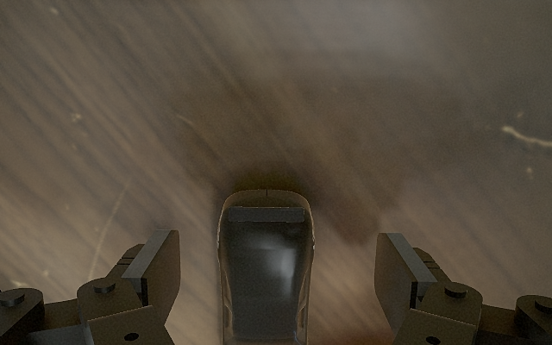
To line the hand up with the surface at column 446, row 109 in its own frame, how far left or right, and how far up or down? To line the gripper up with the surface at column 446, row 109 in its own frame, it should move 5.6 cm to the right and 4.8 cm up.
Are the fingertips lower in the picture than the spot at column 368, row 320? No.
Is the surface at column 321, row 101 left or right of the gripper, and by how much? Measured sideways from the fingers, the position of the surface at column 321, row 101 is 1.4 cm to the right.
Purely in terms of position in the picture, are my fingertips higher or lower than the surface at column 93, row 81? In the picture, the fingertips appear lower than the surface at column 93, row 81.
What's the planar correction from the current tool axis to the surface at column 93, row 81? The end effector points straight at the surface at column 93, row 81 after shifting 6.0 cm to the left and 5.8 cm up.
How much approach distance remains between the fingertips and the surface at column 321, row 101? In the pointing direction, the distance still to close between the jaws and the surface at column 321, row 101 is 1.2 cm.
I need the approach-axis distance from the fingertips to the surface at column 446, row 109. The fingertips would come level with the surface at column 446, row 109 after a forward move of 1.3 cm.
